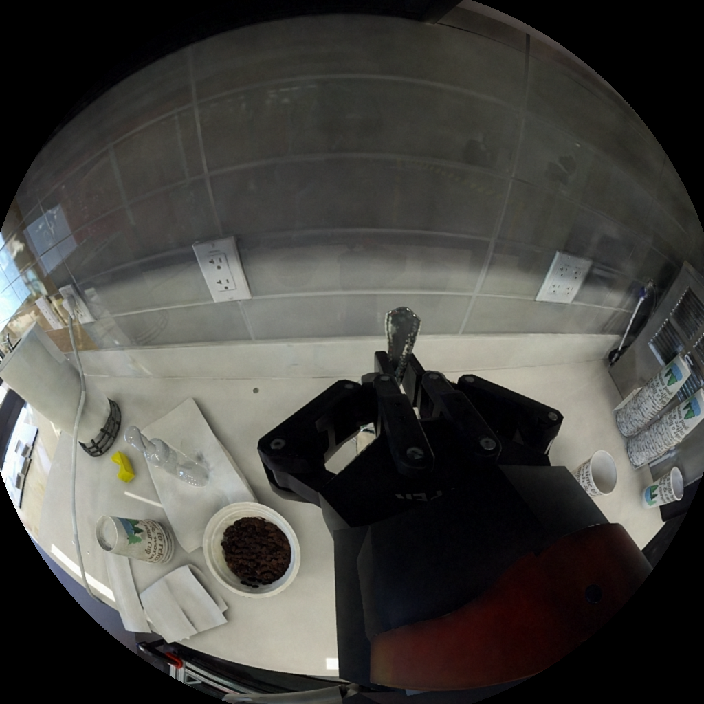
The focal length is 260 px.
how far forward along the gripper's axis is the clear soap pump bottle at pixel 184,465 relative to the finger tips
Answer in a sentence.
For the fingertips to be even with the clear soap pump bottle at pixel 184,465, the arm must advance 9.4 centimeters.

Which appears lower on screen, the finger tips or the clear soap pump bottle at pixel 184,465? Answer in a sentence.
The clear soap pump bottle at pixel 184,465 is lower in the image.

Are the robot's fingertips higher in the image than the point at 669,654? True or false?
True.

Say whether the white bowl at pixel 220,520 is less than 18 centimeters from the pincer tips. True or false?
false

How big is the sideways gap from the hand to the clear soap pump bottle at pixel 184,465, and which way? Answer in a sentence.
Taken left-right from the claw, the clear soap pump bottle at pixel 184,465 is located 29.9 centimeters left.

